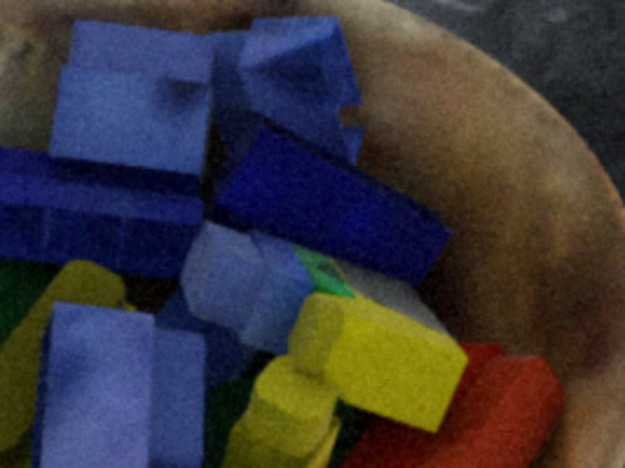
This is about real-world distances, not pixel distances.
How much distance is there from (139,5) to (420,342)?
0.219m

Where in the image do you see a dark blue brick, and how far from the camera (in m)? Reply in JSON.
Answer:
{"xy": [340, 197], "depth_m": 0.644}

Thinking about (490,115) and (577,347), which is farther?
(490,115)

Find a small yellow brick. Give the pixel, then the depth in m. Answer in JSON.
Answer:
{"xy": [293, 405], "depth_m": 0.553}

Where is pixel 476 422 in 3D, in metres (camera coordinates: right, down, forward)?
(0.061, 0.071, 0.579)

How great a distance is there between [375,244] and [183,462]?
0.144 m

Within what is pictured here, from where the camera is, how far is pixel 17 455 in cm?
58.0

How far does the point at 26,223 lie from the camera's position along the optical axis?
2.134ft

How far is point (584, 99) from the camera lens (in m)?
0.774

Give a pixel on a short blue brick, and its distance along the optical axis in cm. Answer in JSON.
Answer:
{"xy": [246, 78], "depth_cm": 64.6}

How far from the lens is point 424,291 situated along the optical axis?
0.687 metres

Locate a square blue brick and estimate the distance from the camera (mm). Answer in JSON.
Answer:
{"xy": [125, 99], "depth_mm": 634}

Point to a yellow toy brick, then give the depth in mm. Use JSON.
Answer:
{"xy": [371, 361], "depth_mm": 564}

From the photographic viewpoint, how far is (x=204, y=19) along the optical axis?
687 millimetres

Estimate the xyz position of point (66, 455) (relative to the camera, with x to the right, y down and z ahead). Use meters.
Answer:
(-0.086, 0.078, 0.540)

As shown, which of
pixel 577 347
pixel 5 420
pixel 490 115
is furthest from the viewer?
pixel 490 115

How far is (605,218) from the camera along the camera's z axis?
2.051 feet

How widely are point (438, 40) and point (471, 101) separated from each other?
30 mm

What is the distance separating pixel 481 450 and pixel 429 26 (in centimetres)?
19.6

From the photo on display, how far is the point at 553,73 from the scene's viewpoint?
782mm

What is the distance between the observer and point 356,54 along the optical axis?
0.681m
